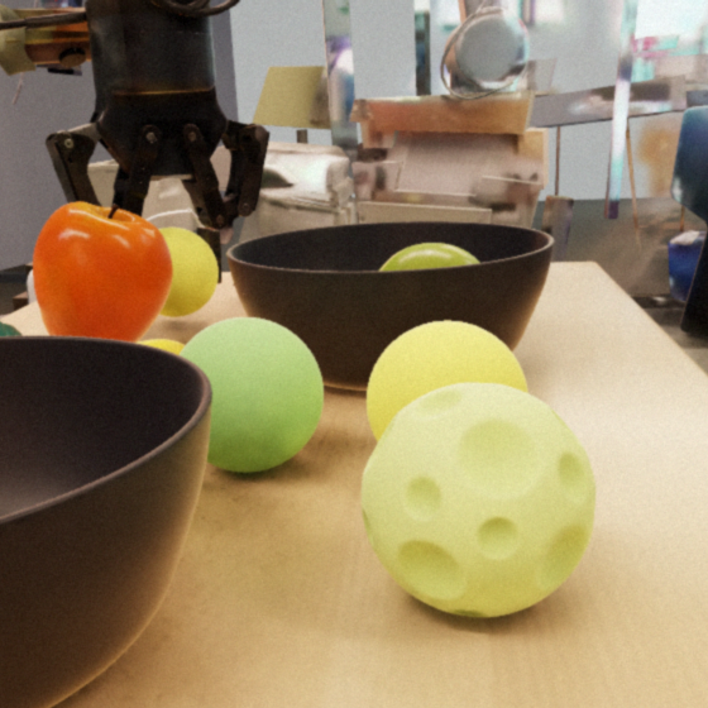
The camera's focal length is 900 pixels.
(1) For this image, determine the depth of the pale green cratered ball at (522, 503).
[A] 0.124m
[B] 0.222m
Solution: B
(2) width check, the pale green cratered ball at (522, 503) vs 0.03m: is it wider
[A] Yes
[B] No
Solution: A
